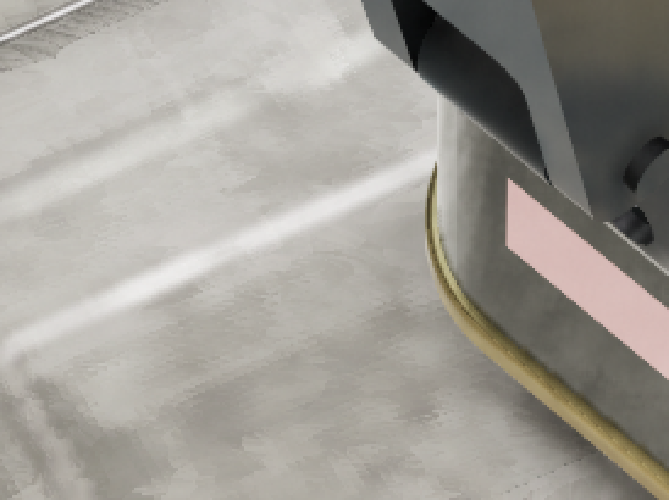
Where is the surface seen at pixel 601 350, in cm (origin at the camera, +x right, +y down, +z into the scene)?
(2.6, 1.0, 55.8)

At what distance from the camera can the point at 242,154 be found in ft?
1.985

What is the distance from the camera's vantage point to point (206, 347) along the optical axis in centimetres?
59.4

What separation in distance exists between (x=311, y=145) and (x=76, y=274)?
2.9 centimetres

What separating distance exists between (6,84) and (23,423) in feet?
0.135

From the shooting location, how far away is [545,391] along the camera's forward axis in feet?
1.875

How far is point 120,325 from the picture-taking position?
595 mm

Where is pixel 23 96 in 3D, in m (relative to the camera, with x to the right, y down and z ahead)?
(-0.033, -0.016, 0.609)

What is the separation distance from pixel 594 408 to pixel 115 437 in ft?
0.170

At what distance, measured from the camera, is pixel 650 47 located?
0.442 meters

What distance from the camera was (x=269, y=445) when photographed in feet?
1.928

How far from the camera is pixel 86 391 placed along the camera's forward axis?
0.592 meters

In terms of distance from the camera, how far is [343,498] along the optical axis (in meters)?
0.584

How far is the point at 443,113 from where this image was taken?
55.6cm

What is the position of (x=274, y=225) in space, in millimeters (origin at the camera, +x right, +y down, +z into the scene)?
(-6, -3, 601)

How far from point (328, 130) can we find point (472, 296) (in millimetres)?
40
